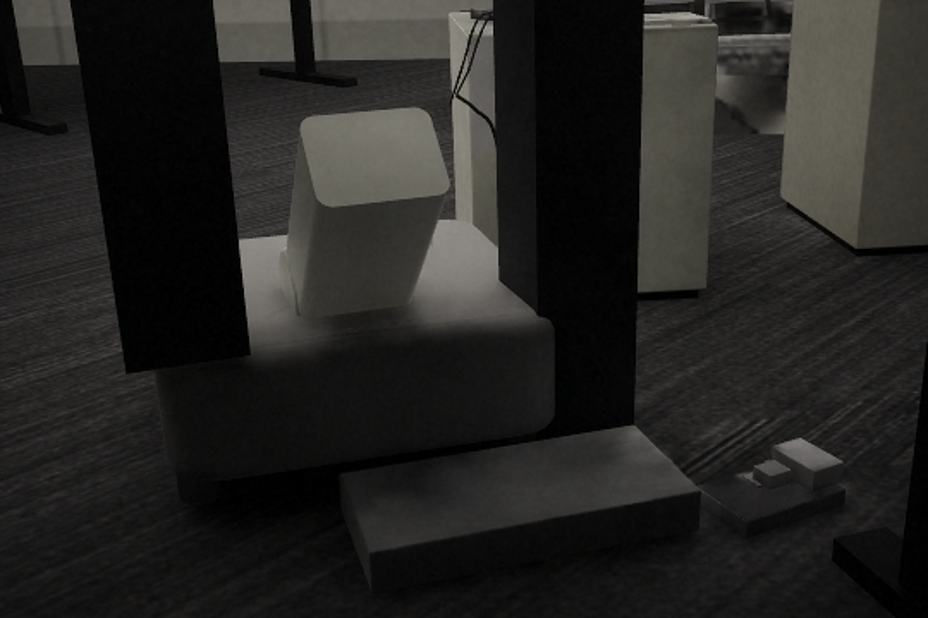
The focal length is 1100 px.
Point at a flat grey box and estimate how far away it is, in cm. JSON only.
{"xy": [444, 527], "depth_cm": 123.2}
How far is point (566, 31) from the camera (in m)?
1.28
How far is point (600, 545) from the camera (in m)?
1.27
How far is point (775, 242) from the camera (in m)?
2.40
